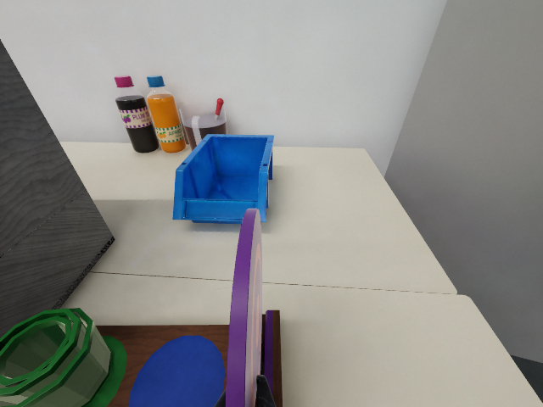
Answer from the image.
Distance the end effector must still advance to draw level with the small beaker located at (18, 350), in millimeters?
Approximately 44 millimeters
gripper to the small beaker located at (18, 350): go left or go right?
Left
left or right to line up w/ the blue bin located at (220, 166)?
Left
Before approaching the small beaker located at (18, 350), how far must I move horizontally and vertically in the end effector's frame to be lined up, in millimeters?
Left: 154 millimeters / down: 42 millimeters
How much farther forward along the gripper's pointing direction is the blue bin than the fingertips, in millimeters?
Approximately 368 millimeters
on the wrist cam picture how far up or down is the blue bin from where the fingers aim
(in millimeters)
Up: 11 millimeters
